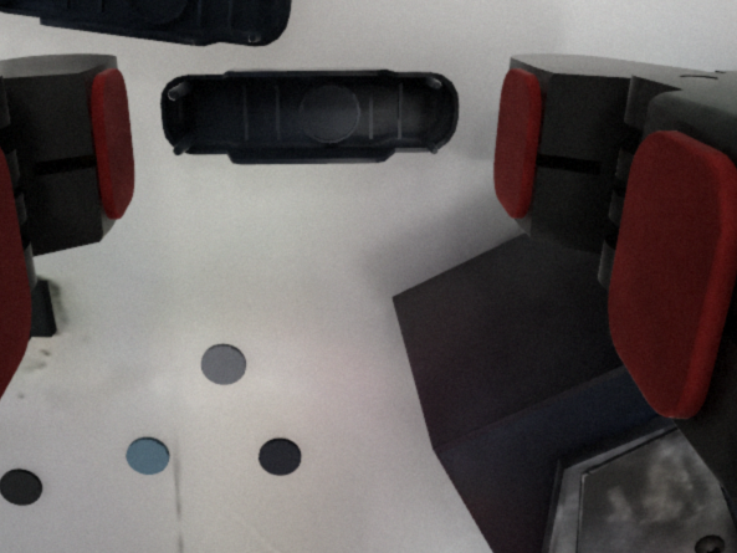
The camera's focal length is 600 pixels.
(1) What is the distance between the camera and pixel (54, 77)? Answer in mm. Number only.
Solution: 112
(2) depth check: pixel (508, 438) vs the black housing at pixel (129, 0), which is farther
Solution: black housing at pixel (129, 0)
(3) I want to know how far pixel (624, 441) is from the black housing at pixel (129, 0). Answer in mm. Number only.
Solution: 169
